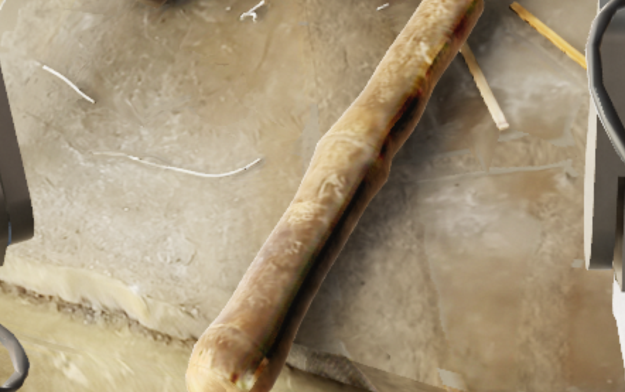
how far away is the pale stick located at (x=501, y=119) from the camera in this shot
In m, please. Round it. 2.1 meters
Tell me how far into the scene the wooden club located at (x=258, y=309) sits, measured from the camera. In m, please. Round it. 2.0 meters
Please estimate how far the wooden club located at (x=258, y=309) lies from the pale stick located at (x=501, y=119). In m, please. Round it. 0.2 meters
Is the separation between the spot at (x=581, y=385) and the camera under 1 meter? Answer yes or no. no
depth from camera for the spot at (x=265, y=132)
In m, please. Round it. 2.1 meters
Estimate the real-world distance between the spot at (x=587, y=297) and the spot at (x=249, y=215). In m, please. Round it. 0.2 meters
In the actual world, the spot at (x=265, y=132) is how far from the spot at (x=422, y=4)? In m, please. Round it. 0.1 meters
